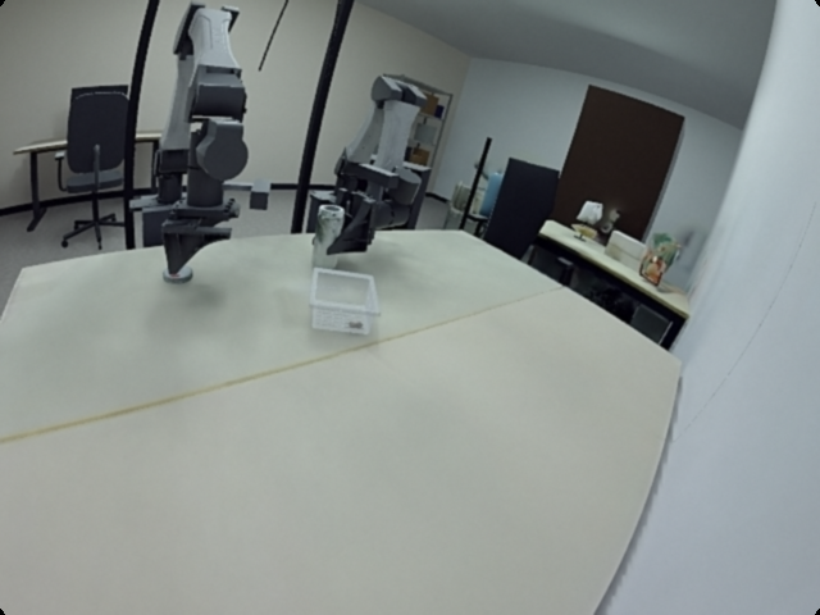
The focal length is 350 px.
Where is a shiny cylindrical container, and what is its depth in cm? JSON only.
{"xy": [324, 231], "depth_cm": 60.0}
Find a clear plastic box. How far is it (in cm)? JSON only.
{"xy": [355, 303], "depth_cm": 55.4}
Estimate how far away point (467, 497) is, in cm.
29.6
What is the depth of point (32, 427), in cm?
18.3
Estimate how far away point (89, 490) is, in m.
0.17
